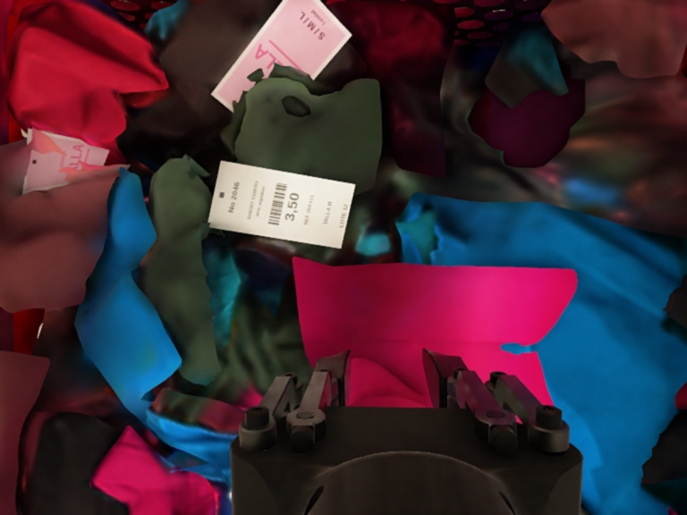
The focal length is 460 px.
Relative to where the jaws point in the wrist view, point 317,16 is 20.1 centimetres up.
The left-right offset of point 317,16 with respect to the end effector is 4.4 centimetres to the left.
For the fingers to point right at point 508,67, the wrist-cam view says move up.
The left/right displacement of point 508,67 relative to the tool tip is 8.9 centimetres to the right.
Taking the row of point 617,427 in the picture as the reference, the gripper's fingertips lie above it.
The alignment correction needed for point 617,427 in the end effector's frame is 12.8 centimetres to the right and 4.4 centimetres down.
